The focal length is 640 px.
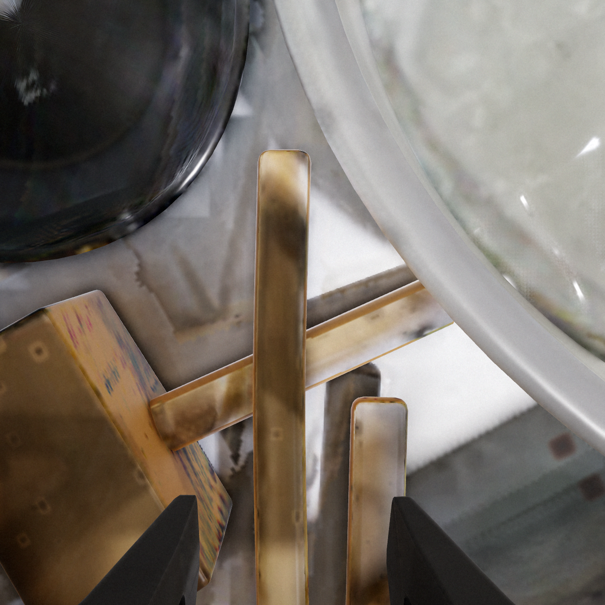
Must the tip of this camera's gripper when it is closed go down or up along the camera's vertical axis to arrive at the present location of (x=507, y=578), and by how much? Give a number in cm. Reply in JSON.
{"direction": "down", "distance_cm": 4.6}

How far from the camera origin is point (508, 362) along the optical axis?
3.87 inches

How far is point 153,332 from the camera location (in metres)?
0.184

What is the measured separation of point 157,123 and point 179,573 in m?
0.119

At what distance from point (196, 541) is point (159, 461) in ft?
0.181

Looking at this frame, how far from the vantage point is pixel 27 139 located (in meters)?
0.172

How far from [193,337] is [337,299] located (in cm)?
4.3

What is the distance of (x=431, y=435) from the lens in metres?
0.190

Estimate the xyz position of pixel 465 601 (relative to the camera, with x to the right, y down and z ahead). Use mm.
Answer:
(18, 33, 71)

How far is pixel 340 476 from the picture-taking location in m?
0.191

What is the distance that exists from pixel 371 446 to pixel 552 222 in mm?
73

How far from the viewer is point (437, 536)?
0.087 m

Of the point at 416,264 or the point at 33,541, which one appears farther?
the point at 33,541

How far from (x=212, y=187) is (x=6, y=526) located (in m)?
0.099

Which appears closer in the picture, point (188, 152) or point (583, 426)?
point (583, 426)

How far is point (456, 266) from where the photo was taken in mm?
99

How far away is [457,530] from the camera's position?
0.194 metres

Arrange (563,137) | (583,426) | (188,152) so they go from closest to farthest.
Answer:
(583,426), (563,137), (188,152)

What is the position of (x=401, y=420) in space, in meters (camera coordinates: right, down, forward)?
(0.026, 0.031, 0.168)

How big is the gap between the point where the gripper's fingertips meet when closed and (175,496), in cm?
5.8

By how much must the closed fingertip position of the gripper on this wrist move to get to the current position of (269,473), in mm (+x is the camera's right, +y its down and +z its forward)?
(-6, 2, 39)

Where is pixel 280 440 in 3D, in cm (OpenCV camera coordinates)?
(-0.5, 3.1, 14.4)

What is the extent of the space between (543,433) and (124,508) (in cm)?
12.0

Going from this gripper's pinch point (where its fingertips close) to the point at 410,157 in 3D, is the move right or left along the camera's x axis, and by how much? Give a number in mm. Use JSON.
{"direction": "right", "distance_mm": 21}

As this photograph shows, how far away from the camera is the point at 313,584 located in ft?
0.642

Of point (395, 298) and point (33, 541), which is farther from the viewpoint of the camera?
point (395, 298)

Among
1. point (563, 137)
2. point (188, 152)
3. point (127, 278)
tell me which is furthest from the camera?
point (127, 278)
